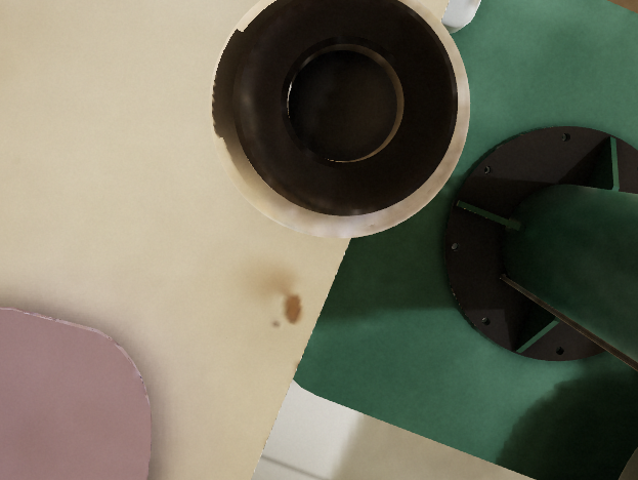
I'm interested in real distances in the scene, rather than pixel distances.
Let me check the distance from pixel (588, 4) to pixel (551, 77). Around 8.2 centimeters
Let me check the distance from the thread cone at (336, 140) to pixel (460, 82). Around 2.3 centimeters
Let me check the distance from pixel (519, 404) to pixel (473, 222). Around 21.0 centimeters
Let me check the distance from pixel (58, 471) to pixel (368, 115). Around 17.8 centimeters
